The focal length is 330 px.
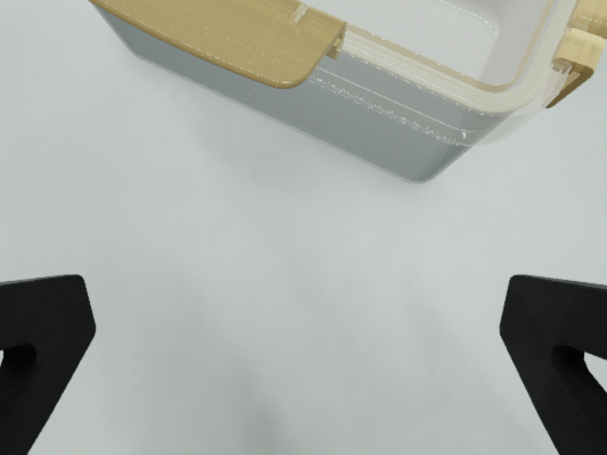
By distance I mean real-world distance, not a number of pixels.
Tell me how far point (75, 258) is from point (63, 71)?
0.311 feet

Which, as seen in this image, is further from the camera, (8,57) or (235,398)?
(8,57)

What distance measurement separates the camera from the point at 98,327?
5.78 inches

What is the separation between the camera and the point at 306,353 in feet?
0.469

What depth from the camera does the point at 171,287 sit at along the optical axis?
149 mm

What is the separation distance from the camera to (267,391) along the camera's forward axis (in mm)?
141

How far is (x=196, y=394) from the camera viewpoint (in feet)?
0.464

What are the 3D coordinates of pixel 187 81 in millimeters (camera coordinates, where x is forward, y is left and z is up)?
(166, 57, 72)

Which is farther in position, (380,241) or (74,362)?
(380,241)

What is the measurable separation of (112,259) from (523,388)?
187mm

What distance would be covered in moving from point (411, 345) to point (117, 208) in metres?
0.146

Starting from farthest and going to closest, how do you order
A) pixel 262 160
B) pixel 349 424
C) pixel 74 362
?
pixel 262 160 → pixel 349 424 → pixel 74 362

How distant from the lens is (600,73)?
0.533 feet

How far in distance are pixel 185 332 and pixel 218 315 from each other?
1.6 cm

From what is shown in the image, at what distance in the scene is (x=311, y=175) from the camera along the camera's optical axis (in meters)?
0.157

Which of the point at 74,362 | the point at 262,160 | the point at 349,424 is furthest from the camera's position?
the point at 262,160

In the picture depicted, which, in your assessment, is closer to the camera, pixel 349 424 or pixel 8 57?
pixel 349 424

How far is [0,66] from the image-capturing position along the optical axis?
0.170 m

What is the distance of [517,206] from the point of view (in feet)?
0.498

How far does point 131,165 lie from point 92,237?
37 mm

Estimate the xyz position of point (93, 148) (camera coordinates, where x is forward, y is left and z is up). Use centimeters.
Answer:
(16.1, 9.9, 3.8)

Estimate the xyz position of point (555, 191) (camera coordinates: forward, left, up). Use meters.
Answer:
(0.153, -0.118, 0.017)

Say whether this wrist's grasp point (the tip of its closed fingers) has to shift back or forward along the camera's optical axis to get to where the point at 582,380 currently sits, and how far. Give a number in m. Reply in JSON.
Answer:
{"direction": "back", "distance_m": 0.017}

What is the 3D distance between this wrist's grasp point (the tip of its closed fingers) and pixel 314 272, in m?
0.079

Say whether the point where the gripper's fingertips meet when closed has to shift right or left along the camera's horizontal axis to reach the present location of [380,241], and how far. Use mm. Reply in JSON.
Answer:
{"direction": "right", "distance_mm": 37}

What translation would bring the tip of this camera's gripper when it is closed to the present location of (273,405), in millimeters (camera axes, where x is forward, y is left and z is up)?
(70, 11, -59)
